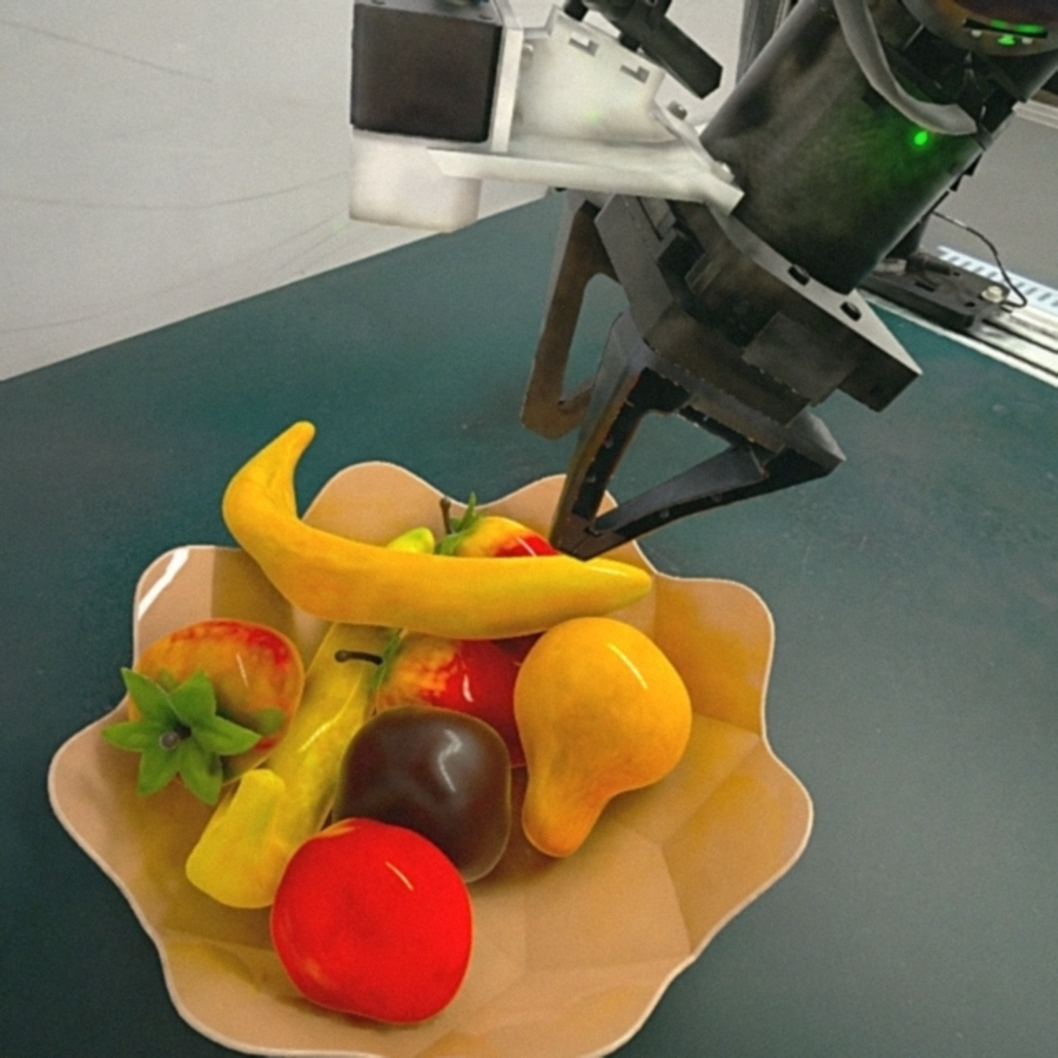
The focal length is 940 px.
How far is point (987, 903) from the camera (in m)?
0.351
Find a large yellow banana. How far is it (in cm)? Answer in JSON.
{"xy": [452, 597], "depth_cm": 33.8}
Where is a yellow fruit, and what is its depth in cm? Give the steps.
Pixel: (588, 670)
Edges: (527, 768), (663, 655)
Size in pixels = sqrt((663 - 527)^2 + (768 - 655)^2) = 177 px
Real size: about 6.1 cm
Depth = focal length * real size / size in pixels = 940 * 6.1 / 177 = 32.4 cm
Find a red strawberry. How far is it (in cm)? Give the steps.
Pixel: (218, 706)
Edges: (140, 761), (282, 634)
Size in pixels = sqrt((282 - 140)^2 + (761 - 634)^2) = 191 px
Real size: about 6.0 cm
Depth = focal length * real size / size in pixels = 940 * 6.0 / 191 = 29.5 cm
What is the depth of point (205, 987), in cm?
25.3
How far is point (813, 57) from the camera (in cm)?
21.0
